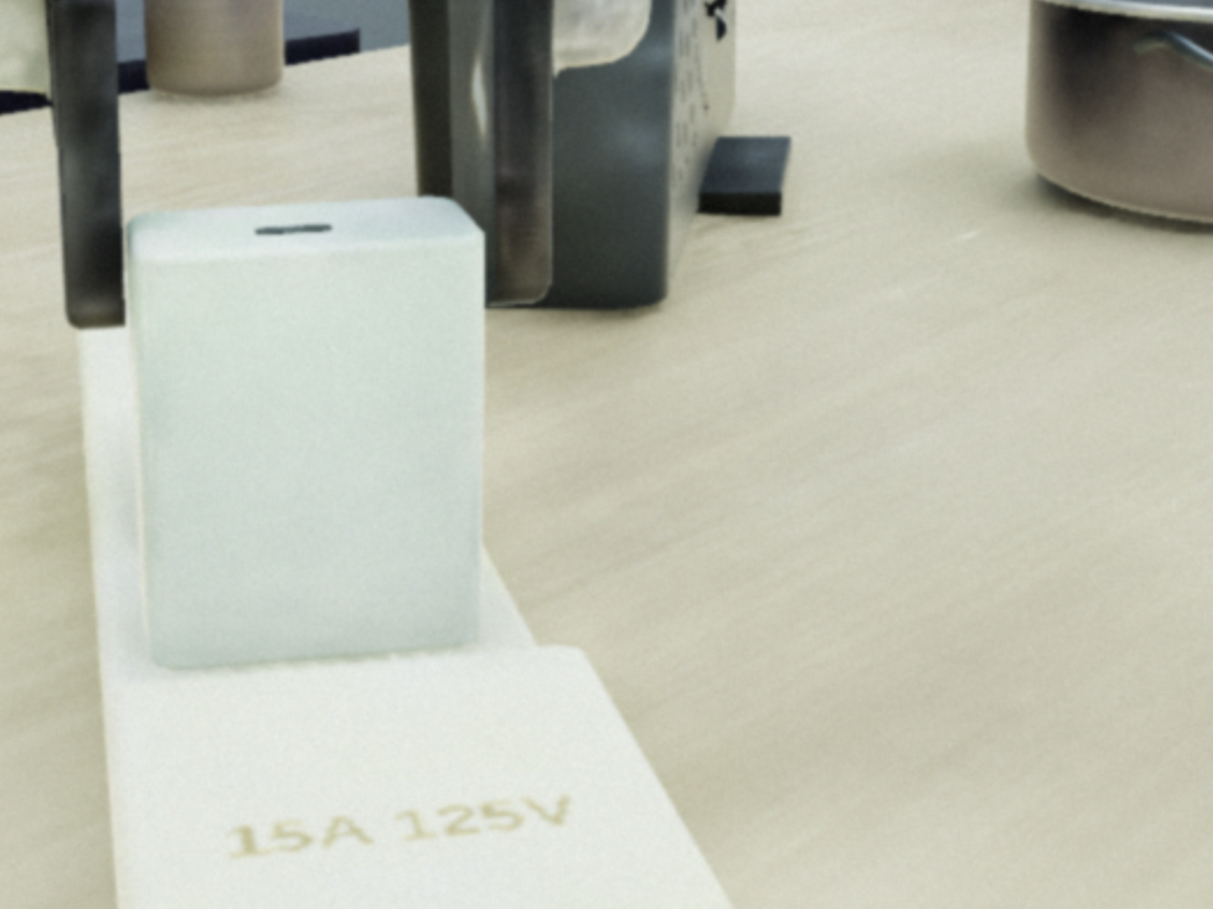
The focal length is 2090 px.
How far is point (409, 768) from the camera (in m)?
0.191
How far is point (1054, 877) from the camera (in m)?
0.235
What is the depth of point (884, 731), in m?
0.270
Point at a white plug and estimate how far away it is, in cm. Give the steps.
Location: (256, 492)
Edges: (303, 204), (321, 658)
Size in pixels = √((321 - 303)² + (658 - 204)²) = 454 px
Real size ≈ 5.1 cm
Depth = focal length · real size / size in pixels = 2090 · 5.1 / 454 = 23.5 cm
